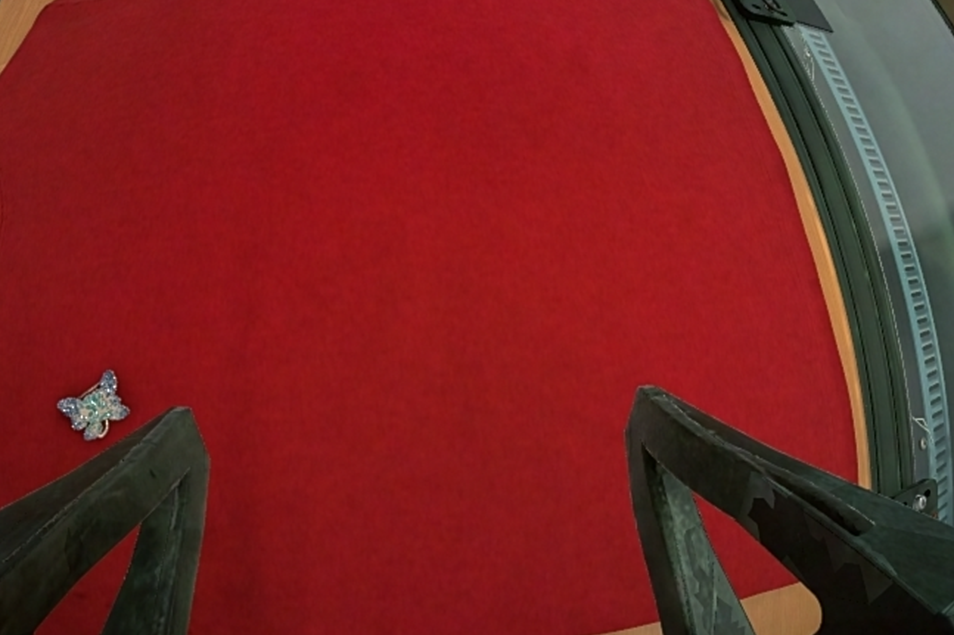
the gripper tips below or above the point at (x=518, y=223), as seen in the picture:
below
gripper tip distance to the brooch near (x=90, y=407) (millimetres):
227
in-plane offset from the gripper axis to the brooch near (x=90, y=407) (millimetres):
left 169, down 102
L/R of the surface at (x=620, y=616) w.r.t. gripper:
right
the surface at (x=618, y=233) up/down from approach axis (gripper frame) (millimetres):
down 38
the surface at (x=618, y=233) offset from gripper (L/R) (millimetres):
right 126
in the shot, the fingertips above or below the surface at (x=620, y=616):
above
